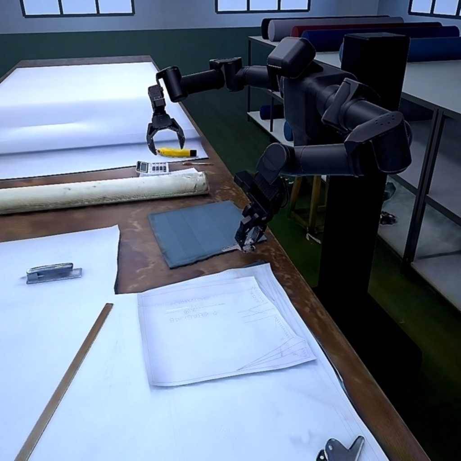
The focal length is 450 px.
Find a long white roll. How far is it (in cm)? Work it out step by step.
Location: (123, 192)
Opposite edges: (102, 180), (105, 203)
Apparent size = √((105 - 102)² + (203 - 180)²) = 23 px
Actual size ≈ 9.3 cm
Distance = focal length · actual size / apparent size = 450 · 9.3 / 23 = 182.0 cm
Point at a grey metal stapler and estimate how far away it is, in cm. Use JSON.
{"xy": [66, 274], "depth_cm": 135.1}
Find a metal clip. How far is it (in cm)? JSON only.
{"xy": [342, 455], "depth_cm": 80.7}
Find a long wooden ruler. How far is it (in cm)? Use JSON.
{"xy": [36, 436], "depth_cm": 86.8}
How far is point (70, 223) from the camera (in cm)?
167.2
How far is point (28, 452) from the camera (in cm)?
83.7
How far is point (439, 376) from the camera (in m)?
2.054
